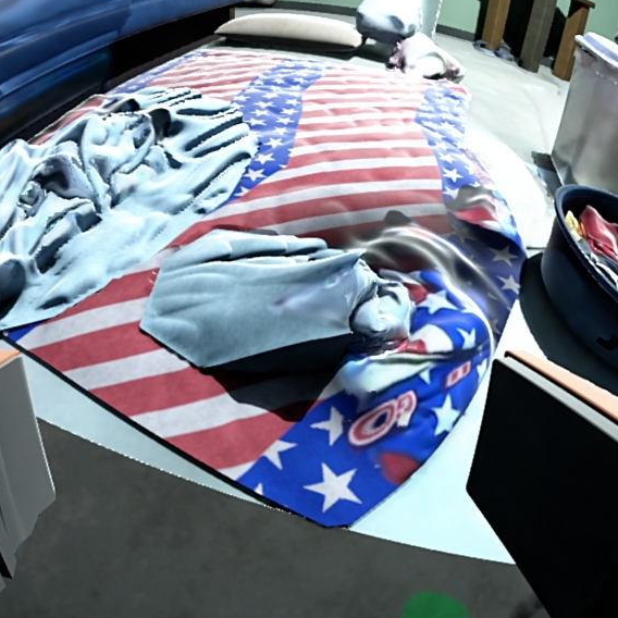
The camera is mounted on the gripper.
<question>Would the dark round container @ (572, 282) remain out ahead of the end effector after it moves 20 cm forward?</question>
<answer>Yes.</answer>
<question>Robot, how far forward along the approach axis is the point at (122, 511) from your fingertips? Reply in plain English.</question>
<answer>15.7 cm forward.</answer>
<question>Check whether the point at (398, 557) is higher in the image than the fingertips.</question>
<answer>No.</answer>
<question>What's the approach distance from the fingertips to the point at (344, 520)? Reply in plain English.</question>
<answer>15.3 cm along the approach axis.</answer>
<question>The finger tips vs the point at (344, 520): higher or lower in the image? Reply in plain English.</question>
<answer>The finger tips are higher in the image.</answer>
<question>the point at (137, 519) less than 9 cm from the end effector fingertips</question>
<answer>No.</answer>
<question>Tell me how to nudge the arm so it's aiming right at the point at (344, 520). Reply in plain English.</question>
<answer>Translate 5.5 cm right and 14.7 cm down.</answer>
